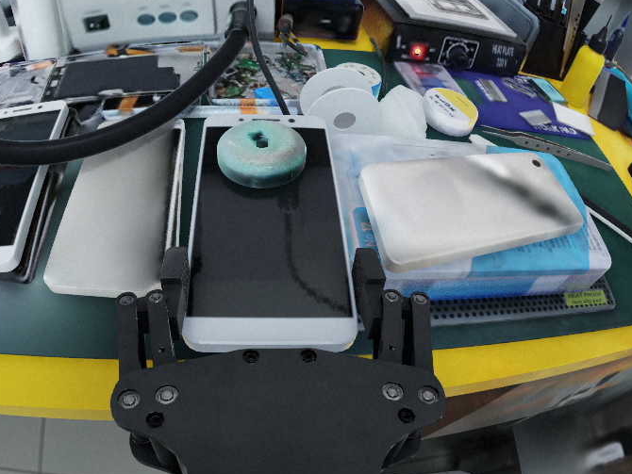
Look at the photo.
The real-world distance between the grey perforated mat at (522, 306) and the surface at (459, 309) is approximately 4.6 cm.
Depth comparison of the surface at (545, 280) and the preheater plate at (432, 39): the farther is the preheater plate at (432, 39).
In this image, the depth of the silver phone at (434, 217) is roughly 21.5 cm.
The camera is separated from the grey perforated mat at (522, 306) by 23.9 cm.
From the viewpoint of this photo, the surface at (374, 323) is 14.1 cm away.
